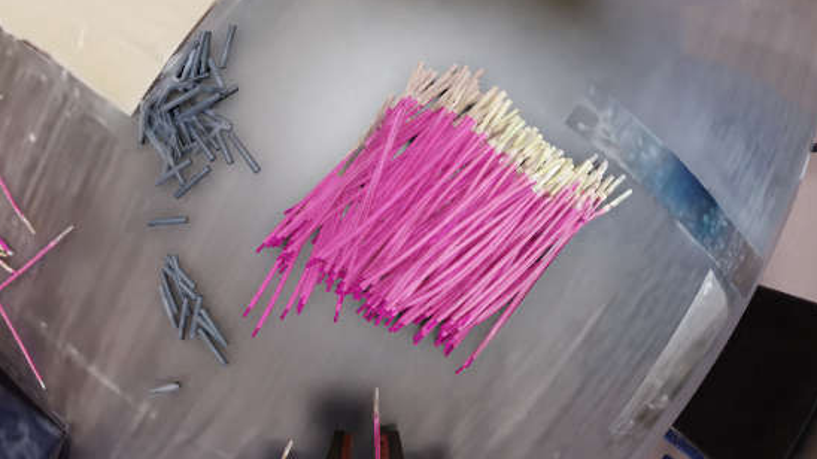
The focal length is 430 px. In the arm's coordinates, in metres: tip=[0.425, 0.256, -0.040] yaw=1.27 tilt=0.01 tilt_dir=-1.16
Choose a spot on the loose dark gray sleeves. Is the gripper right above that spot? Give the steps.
Loose dark gray sleeves: at (181, 58)
Going straight down, the gripper lands at: (368, 437)
Gap right in the picture ≈ -0.078 m
Gap up in the picture ≈ 0.171 m
Picture right, in the arm's axes = (cos(yaw), sin(yaw)) = (cos(1.27), sin(1.27)) = (0.296, 0.955)
Picture up, in the arm's axes = (-sin(yaw), cos(yaw)) = (-0.955, 0.296)
Move = gap right * picture right + gap up * picture up = -0.078 * (0.296, 0.955) + 0.171 * (-0.955, 0.296) = (-0.186, -0.024) m
Target = tip + move = (0.425, 0.256) + (-0.186, -0.024) = (0.239, 0.232) m
Length of the move = sqrt((-0.186)^2 + (-0.024)^2) = 0.188 m
Lined up (within 0.02 m)? 0.188 >= 0.02, so no
